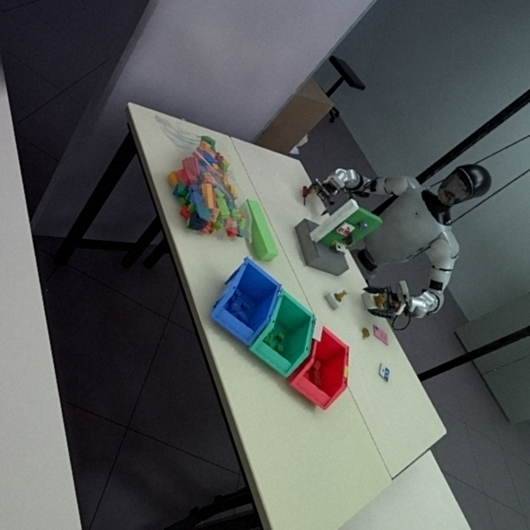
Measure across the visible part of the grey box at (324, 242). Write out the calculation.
Real span ≈ 23.9 cm
Opposite edges: (308, 266), (355, 201)
Span in the image = sqrt((355 - 308)^2 + (266 - 201)^2) = 80 px
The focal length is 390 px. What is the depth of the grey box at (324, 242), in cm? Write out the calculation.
Depth = focal length * real span / span in the image = 390 * 23.9 / 80 = 116.5 cm
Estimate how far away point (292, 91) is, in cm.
138.1
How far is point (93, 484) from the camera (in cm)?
119.7
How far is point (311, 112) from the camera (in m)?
1.737
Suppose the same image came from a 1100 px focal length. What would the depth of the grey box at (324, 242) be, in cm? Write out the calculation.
Depth = focal length * real span / span in the image = 1100 * 23.9 / 80 = 328.6 cm
